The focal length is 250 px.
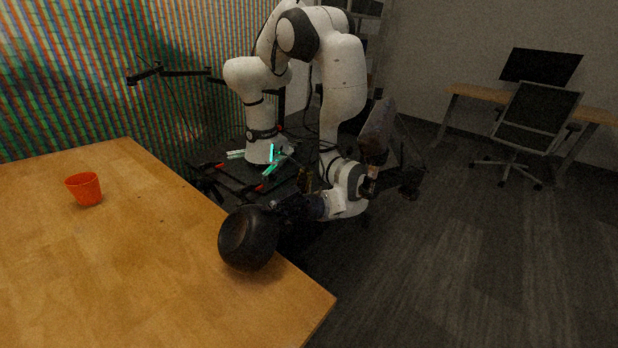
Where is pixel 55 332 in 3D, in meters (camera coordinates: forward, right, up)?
(0.462, -0.477, -0.297)

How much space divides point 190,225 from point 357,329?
98.0cm

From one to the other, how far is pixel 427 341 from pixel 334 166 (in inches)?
42.43

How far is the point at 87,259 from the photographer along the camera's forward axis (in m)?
0.596

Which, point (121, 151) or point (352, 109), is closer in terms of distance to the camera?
point (352, 109)

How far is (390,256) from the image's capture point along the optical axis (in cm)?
161.6

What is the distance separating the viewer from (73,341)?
453 mm

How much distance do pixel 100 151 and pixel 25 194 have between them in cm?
30.0

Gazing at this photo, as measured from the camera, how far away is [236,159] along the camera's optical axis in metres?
1.069

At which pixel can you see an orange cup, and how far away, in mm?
[87,186], 716 mm

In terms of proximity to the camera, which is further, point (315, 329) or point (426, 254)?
point (426, 254)

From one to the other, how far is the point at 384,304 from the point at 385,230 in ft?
1.926

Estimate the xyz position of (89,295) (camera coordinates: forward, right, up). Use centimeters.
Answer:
(52.5, -46.8, -25.9)

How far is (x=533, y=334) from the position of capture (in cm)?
126.2

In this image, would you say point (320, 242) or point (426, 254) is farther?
point (426, 254)

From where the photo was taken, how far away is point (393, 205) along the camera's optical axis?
2084 millimetres

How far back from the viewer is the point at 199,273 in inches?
23.26

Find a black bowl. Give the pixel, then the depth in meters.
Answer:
(239,248), 0.537 meters

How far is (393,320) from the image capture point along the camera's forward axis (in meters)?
1.264
